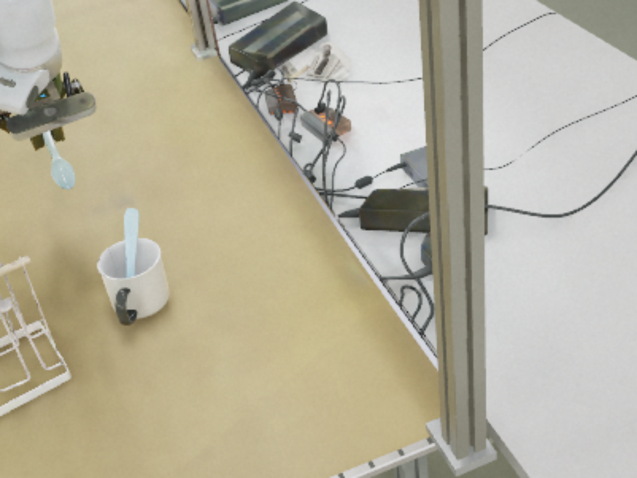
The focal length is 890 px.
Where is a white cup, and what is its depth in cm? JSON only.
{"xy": [146, 297], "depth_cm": 131.0}
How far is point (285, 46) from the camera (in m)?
1.97
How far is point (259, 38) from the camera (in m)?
2.01
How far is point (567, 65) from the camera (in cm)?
183.8
